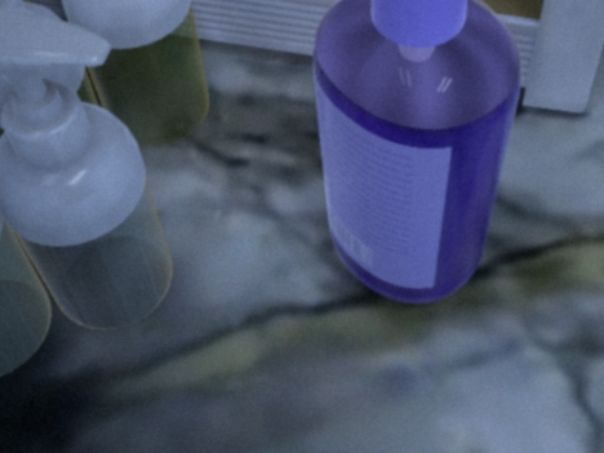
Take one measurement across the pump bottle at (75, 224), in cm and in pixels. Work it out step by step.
Physical span ≈ 5.1 cm
Endpoints: (22, 245), (152, 195)
Span in the image = √((152 − 22)² + (245 − 195)²) = 139 px
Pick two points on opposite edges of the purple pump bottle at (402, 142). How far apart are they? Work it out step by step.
Physical span ≈ 6.8 cm
Endpoints: (318, 131), (505, 156)
Span in the image = √((505 − 318)² + (156 − 131)²) = 189 px
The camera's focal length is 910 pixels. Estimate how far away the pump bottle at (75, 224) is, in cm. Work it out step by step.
Depth = focal length × physical span ÷ span in the image = 910 × 5.1 ÷ 139 = 33.4 cm
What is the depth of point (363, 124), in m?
0.299
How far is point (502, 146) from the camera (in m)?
0.318
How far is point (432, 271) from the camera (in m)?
0.361
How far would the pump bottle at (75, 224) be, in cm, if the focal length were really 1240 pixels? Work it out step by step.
Depth = focal length × physical span ÷ span in the image = 1240 × 5.1 ÷ 139 = 45.5 cm
